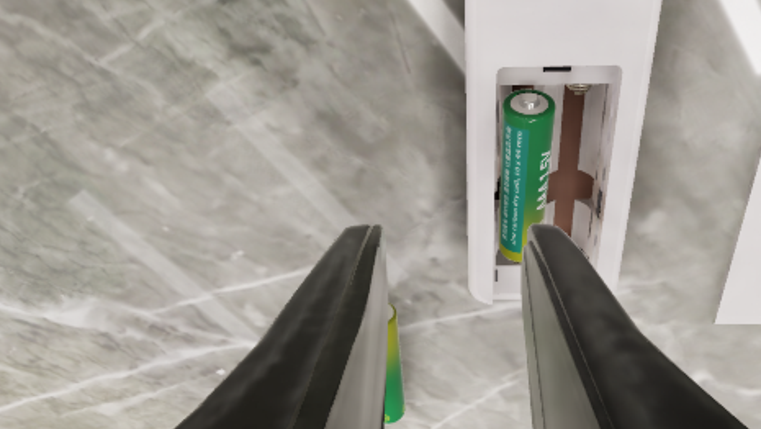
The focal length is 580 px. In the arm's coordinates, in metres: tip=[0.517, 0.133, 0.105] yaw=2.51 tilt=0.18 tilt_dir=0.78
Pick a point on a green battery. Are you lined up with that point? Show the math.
Green battery: at (537, 115)
Going straight down, the gripper lands at: (462, 121)
Gap right in the image ≈ 0.014 m
Gap up in the image ≈ 0.015 m
Image right, in the arm's axes = (cos(yaw), sin(yaw)) = (cos(2.51), sin(2.51)) = (-0.807, 0.590)
Image up, in the arm's axes = (-sin(yaw), cos(yaw)) = (-0.590, -0.807)
Move = gap right × image right + gap up × image up = 0.014 × (-0.807, 0.590) + 0.015 × (-0.590, -0.807) = (-0.020, -0.004) m
Target = tip + move = (0.517, 0.133) + (-0.020, -0.004) = (0.497, 0.129) m
Length of the move = √((-0.020)² + (-0.004)²) = 0.02040 m
Lined up (within 0.02 m)? 0.02040 ≥ 0.02, so no
